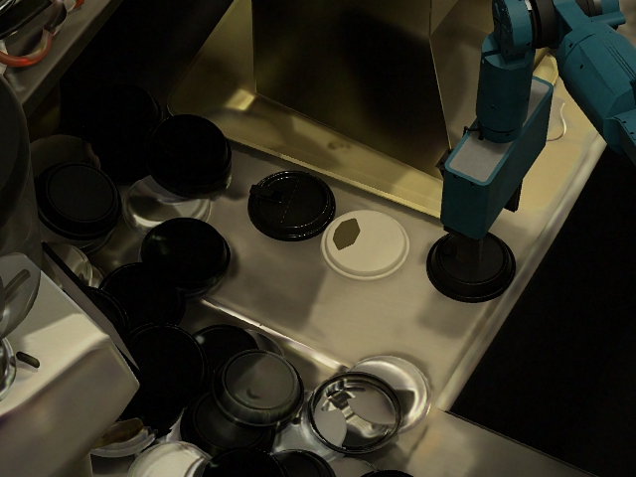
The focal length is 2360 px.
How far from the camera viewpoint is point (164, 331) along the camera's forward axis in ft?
7.424

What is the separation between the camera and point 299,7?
92.76 inches

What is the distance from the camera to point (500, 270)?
7.729 feet

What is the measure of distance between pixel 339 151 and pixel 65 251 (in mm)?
312

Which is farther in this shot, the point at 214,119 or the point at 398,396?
the point at 214,119

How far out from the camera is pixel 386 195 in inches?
95.17

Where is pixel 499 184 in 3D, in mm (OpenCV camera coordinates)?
(167, -50, 2183)

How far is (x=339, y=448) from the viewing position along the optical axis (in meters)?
2.228

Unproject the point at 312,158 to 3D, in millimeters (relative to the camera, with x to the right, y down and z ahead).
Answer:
(-6, -83, 2448)

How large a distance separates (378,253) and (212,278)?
0.561 feet

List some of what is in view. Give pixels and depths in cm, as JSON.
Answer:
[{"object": "black lid", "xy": [198, 161], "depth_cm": 239.4}]

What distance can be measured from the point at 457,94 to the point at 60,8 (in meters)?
0.517

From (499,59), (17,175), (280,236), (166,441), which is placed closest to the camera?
(17,175)

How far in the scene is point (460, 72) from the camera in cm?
251.9

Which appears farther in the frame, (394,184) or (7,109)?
(394,184)

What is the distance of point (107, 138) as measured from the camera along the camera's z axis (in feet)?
8.041

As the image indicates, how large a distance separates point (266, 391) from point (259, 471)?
0.285ft

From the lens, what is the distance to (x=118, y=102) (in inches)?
97.60
